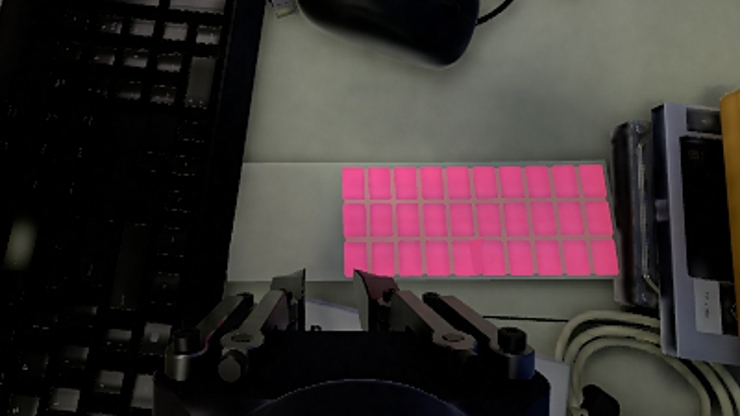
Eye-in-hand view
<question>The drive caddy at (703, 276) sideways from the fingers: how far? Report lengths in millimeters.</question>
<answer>Estimate: 193 millimeters right.</answer>
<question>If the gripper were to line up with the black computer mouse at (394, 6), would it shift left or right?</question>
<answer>Going by the photo, right.</answer>
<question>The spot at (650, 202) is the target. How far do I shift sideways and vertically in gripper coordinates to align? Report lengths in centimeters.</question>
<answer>It's 17.3 centimeters right and 3.1 centimeters up in the gripper's frame.</answer>
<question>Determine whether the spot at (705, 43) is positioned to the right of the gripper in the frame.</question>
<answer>Yep.</answer>
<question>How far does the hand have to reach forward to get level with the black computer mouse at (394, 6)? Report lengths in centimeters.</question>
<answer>4.1 centimeters in the pointing direction.</answer>
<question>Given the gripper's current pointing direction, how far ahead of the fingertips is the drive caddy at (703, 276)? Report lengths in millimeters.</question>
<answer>15 millimeters more.</answer>
